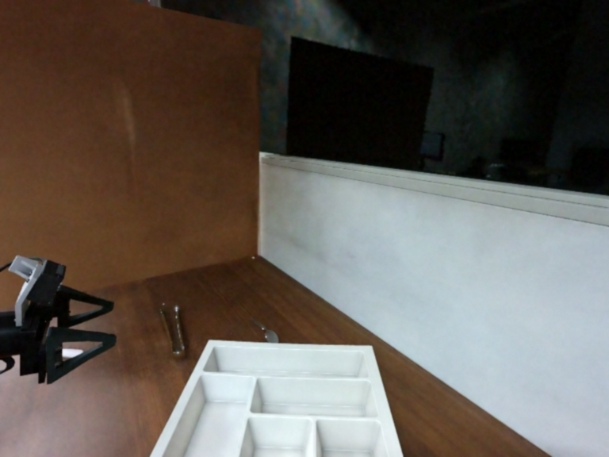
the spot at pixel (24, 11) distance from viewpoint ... 70.9cm
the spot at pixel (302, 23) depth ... 91.3cm
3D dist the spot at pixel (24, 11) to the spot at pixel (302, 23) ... 65.8cm
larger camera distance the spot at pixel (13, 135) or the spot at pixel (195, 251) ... The spot at pixel (195, 251)
